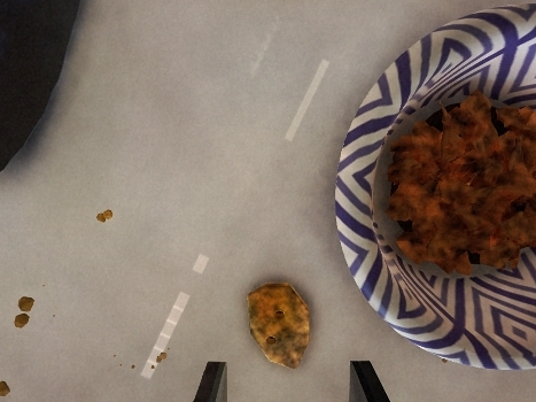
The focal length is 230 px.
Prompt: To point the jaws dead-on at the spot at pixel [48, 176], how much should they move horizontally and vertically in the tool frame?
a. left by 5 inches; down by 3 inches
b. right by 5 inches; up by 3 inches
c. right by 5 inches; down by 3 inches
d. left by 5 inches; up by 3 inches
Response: d.

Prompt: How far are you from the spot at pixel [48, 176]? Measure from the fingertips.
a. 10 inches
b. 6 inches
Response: b.

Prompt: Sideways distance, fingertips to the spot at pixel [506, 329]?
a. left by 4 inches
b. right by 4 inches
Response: b.

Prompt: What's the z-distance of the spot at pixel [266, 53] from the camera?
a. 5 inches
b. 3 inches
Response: a.

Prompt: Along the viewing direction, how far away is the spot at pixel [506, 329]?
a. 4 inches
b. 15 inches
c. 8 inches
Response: a.

